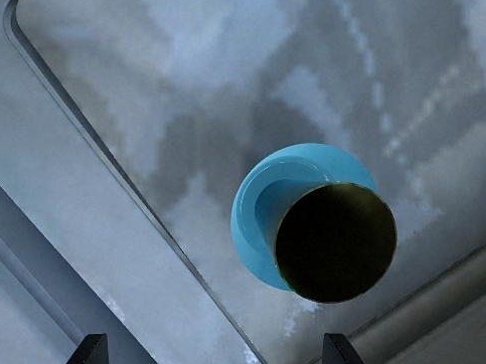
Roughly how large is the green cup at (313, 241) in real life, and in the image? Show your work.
Actual size ≈ 7.9 cm
Opposite edges: (264, 241), (397, 241)
Size in the image = 397 - 264 = 133 px
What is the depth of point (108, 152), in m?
0.266
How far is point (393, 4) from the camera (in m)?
0.247
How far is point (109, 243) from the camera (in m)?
0.266
